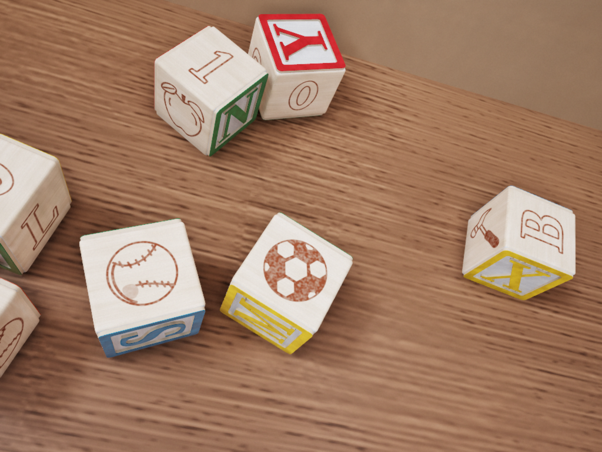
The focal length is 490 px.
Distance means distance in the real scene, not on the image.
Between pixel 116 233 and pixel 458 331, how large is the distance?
13.0cm

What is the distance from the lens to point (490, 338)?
0.192m

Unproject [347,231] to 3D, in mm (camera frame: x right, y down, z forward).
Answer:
(19, 2, 196)

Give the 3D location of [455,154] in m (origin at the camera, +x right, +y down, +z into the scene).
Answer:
(0.073, -0.034, 0.230)

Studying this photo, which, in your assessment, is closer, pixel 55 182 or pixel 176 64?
pixel 55 182

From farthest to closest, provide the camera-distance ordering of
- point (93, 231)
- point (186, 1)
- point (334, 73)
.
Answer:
point (186, 1)
point (334, 73)
point (93, 231)

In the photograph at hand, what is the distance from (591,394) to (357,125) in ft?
0.479

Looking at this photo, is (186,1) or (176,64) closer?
(176,64)

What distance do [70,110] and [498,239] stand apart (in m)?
0.169

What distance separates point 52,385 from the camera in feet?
0.479

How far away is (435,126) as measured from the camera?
0.770 feet

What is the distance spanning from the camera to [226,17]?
0.228 metres

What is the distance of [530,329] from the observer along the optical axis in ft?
0.652

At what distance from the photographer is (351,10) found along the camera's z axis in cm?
21.8

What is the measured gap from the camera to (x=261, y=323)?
158 millimetres

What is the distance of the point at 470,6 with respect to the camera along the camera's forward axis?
20.9 cm

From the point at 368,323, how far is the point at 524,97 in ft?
0.502
